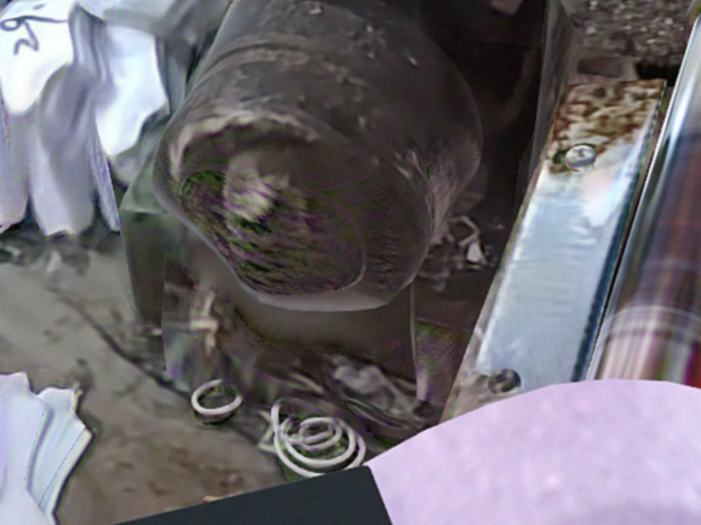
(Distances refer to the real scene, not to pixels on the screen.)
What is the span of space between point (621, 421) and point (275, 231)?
1.322 feet

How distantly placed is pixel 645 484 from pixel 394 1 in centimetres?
42.6

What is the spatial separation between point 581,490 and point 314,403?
0.481 m

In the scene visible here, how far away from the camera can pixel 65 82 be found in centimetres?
76.3

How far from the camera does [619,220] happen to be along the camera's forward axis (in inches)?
20.92

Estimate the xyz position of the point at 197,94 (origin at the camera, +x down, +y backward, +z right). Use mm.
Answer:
(-60, -664, -55)

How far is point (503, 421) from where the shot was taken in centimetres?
27.3

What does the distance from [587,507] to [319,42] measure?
411 millimetres

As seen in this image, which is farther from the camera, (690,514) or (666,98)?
(666,98)

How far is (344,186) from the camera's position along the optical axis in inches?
25.56

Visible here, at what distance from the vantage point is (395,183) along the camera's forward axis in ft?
2.145

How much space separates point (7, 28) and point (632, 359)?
0.412 meters

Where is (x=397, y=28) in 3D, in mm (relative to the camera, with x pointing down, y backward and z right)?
(-86, -668, 17)

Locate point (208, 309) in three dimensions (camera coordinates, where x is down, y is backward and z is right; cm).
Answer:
(1.9, -74.0, -5.7)

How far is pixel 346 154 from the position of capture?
64.1cm

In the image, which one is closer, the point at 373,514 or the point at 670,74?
the point at 373,514

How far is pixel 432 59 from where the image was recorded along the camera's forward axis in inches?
26.53

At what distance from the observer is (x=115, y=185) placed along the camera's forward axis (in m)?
0.772

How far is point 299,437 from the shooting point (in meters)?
0.731

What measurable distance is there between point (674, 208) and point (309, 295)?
0.824ft
